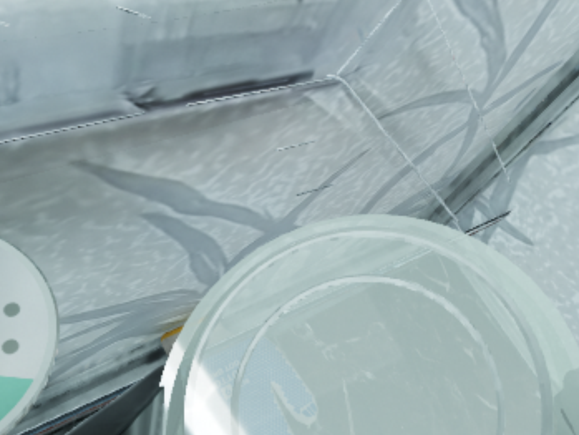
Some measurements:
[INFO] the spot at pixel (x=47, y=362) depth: 0.19 m
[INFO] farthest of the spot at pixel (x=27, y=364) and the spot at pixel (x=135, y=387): the spot at pixel (x=27, y=364)
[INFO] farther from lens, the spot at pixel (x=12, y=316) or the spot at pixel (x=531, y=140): the spot at pixel (x=531, y=140)
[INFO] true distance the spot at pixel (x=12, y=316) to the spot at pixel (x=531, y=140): 0.55 m
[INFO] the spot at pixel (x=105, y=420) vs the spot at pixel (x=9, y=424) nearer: the spot at pixel (x=105, y=420)
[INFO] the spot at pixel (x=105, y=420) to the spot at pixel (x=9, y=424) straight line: 0.13 m
